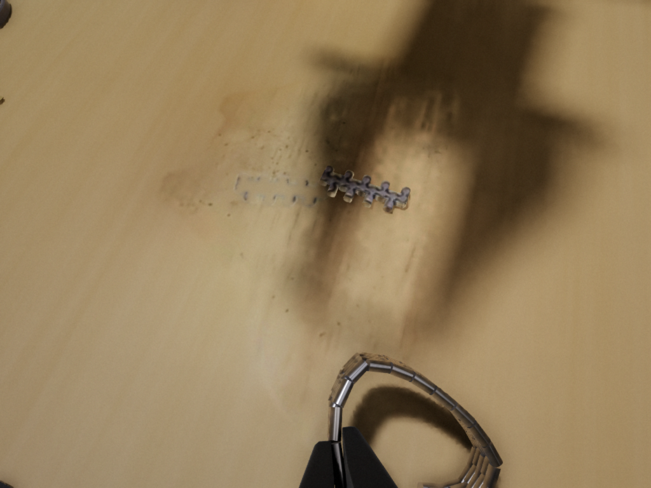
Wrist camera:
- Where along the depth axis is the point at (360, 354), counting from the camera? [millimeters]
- The depth is 118 millimeters.
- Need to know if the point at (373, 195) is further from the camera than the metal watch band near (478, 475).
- Yes
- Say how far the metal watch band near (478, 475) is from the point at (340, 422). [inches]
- Straight line: 1.7 inches.
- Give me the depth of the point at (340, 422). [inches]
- Roughly 4.1 inches.
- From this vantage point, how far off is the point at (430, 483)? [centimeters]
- 12.5 centimeters or so.
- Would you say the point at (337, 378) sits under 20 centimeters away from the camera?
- Yes
